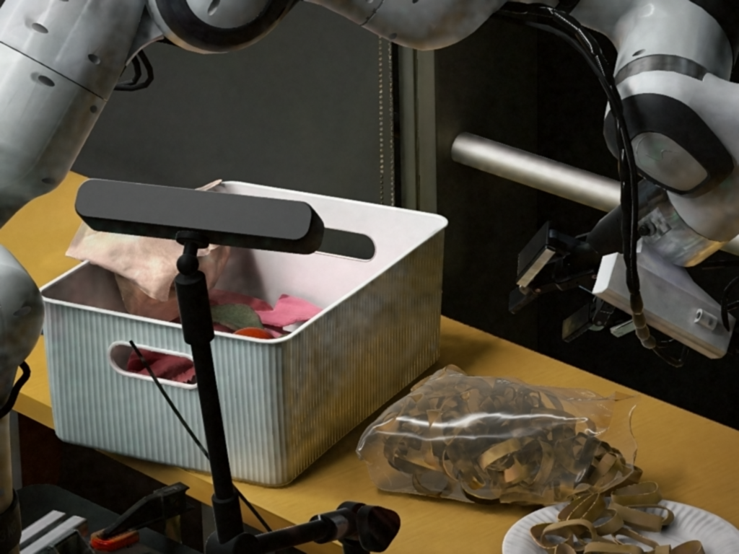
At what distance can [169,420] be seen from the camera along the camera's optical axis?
290.6 cm

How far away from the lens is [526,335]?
11.438ft

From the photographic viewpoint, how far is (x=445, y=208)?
3.333 metres

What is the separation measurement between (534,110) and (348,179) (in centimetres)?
22.8

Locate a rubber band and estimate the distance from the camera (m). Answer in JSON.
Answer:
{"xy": [594, 505], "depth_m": 2.757}

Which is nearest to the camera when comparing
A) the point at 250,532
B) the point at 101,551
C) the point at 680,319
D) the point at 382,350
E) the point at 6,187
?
the point at 6,187

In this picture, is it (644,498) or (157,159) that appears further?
(157,159)

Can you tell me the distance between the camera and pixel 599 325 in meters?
2.632

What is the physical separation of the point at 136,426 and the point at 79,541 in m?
0.262

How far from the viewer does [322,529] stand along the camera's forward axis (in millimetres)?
2247

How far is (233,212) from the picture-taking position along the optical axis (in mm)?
2030

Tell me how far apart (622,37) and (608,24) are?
0.056 ft

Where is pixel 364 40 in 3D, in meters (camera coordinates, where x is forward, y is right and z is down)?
(3.315, -0.006, -0.266)

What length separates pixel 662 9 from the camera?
2.457 meters

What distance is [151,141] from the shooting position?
367.0cm

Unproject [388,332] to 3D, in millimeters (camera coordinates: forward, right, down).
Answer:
(3025, 20, 57)

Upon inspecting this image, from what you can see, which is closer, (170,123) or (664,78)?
(664,78)

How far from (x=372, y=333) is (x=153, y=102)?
29.86 inches
